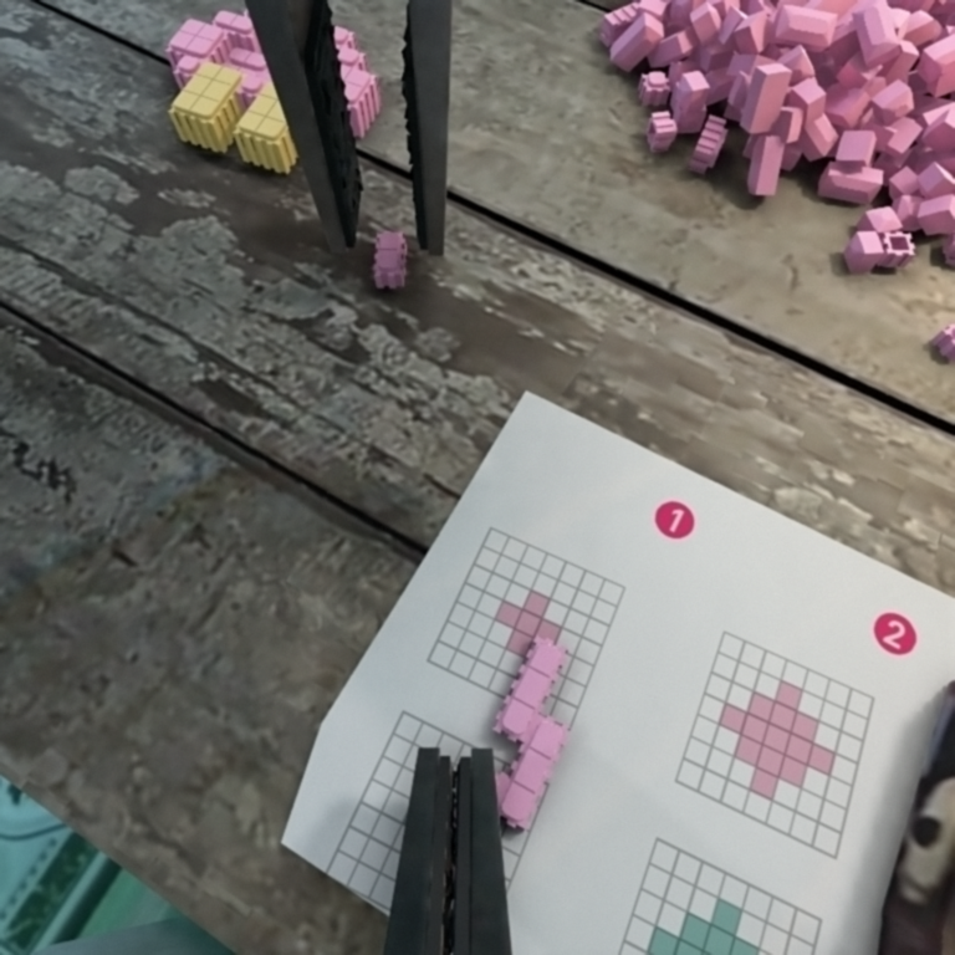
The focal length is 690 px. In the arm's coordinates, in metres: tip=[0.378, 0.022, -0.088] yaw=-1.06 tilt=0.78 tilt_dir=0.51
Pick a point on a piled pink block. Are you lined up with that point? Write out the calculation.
Piled pink block: pixel (807, 34)
Spot straight below the gripper: (457, 793)
Offset right in the picture ≈ 0.094 m
Offset up in the picture ≈ 0.193 m
Picture right, in the arm's axes = (cos(yaw), sin(yaw)) = (cos(-1.06), sin(-1.06)) = (0.489, -0.872)
Picture up, in the arm's axes = (-sin(yaw), cos(yaw)) = (0.872, 0.489)
Move = offset right · picture right + offset up · picture up = 0.094 · (0.489, -0.872) + 0.193 · (0.872, 0.489) = (0.214, 0.012) m
Goal = tip + move = (0.378, 0.022) + (0.214, 0.012) = (0.592, 0.034) m
Distance to move = √(0.214² + 0.012²) = 0.214 m
Lined up (within 0.02 m)? 0.214 ≥ 0.02, so no
